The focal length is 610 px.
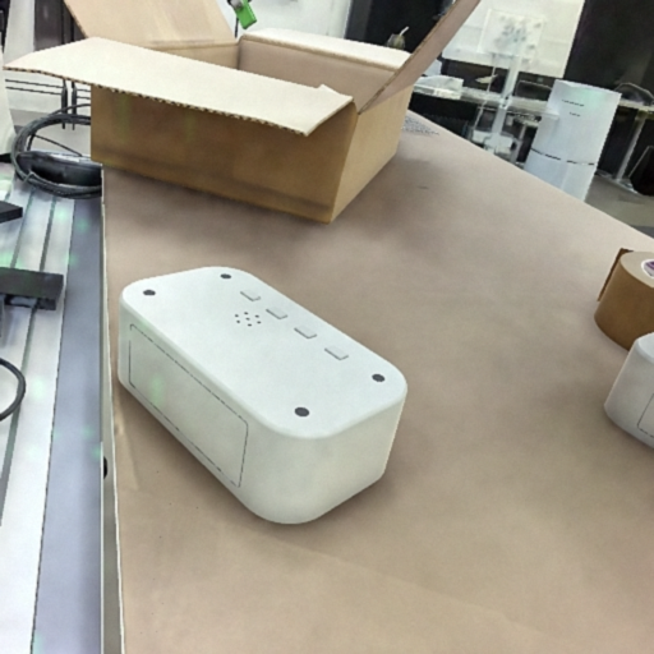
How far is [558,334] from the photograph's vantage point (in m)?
0.436

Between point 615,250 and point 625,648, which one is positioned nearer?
point 625,648

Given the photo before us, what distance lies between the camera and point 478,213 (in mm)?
671

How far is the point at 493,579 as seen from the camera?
23.3cm

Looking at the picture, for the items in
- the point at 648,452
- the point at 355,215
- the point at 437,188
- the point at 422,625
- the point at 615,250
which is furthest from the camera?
the point at 437,188

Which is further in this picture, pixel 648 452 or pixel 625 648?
pixel 648 452

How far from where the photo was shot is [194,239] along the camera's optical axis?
0.470 metres

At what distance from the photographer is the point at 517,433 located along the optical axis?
12.57 inches

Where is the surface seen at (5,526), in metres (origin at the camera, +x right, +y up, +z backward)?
(-0.202, -0.126, -0.386)

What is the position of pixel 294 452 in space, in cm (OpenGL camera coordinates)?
(-1.2, -4.5, -22.0)

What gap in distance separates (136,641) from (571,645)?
0.480ft

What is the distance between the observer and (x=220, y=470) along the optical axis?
247 millimetres

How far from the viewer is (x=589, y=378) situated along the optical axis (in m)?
0.385

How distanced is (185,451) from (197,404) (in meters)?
0.029

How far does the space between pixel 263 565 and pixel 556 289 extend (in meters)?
0.380

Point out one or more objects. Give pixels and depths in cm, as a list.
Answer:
- small white clock (341, 401): 23.7 cm
- open brown cardboard box (222, 132): 54.0 cm

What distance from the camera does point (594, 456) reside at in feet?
1.028

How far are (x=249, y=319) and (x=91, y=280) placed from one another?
18.53 inches
